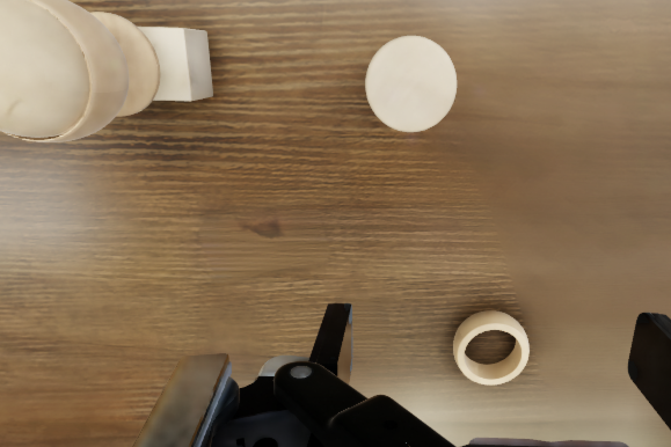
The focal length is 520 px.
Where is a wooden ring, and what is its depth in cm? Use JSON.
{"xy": [469, 330], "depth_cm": 28.4}
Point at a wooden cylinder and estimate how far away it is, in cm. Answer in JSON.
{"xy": [406, 88], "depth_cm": 16.5}
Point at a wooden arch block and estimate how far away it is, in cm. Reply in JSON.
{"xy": [187, 75], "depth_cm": 22.1}
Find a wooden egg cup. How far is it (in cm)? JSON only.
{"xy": [116, 82], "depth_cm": 17.9}
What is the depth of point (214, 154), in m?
0.26
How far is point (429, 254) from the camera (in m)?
0.28
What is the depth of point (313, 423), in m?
0.10
